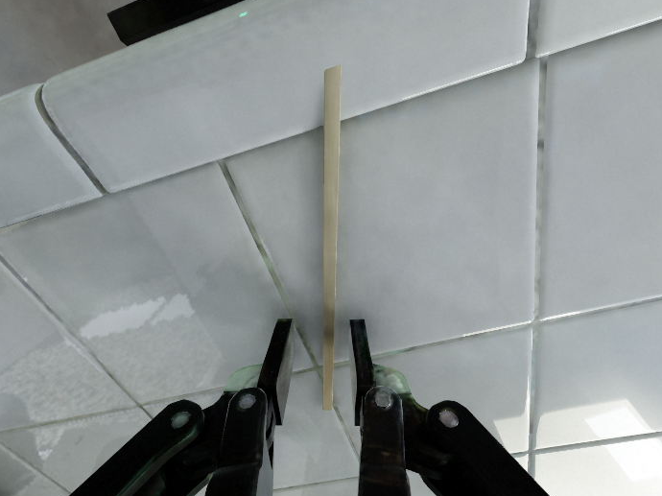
### closest to cam between point (348, 113) and point (44, 453)? Return JSON.
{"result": "point (348, 113)"}

### From the camera's point of view, is point (247, 134) more than 0.17 m away? Return JSON.
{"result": false}

### From the camera, how far is point (259, 454) in m? Return JSON.
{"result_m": 0.071}

### What depth would a depth sensor at the camera report for point (46, 427) in m? Return JSON.
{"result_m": 0.174}

### For this image, is the camera closer to point (207, 225) or not, when compared with point (308, 89)? Return JSON.
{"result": false}

### At what distance from the camera does the thin wooden stick located at (330, 172) appear in m? Return JSON.
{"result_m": 0.102}

